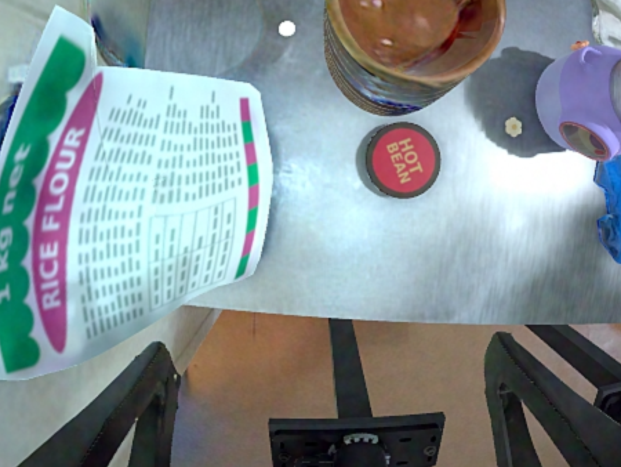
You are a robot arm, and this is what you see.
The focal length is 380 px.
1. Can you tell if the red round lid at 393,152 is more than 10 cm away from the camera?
yes
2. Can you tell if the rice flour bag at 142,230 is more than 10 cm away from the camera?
yes
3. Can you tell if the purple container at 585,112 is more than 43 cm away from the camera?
no
